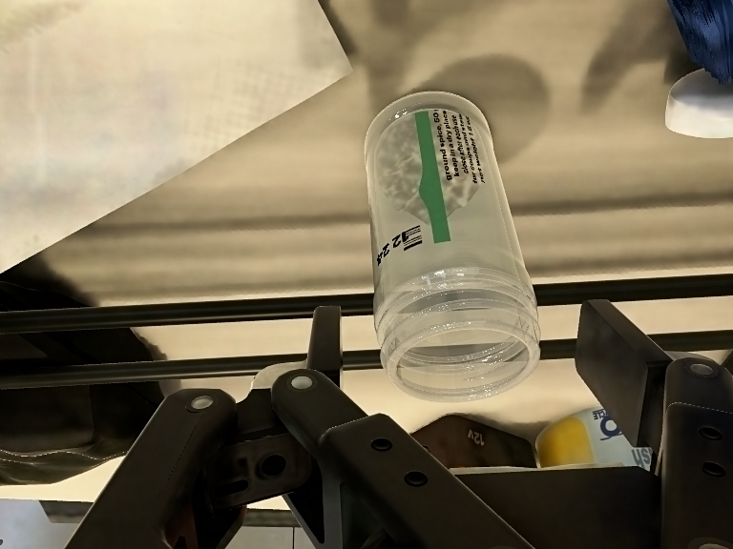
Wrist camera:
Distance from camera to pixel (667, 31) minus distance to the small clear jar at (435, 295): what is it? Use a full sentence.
Seen from the camera, pixel (667, 31) lies further off than the small clear jar at (435, 295) by about 4.2 cm.
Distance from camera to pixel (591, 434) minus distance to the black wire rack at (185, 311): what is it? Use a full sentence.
Seen from the camera, pixel (591, 434) lies further off than the black wire rack at (185, 311) by about 16.6 cm.
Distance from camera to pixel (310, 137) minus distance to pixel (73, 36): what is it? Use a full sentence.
Seen from the camera, pixel (310, 137) lies further off than pixel (73, 36) by about 4.9 cm.
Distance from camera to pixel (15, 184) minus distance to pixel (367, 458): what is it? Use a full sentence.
Seen from the camera, pixel (15, 184) lies further off than pixel (367, 458) by about 11.6 cm.
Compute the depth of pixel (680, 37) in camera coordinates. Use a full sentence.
The estimated depth of pixel (680, 37) from the camera is 20.2 cm.
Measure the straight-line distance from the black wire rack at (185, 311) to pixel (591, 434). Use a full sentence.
Measured point to point, the black wire rack at (185, 311) and pixel (591, 434) are 29.0 cm apart.
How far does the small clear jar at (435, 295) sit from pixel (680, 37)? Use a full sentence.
Pixel (680, 37) and the small clear jar at (435, 295) sit about 13.0 cm from each other.
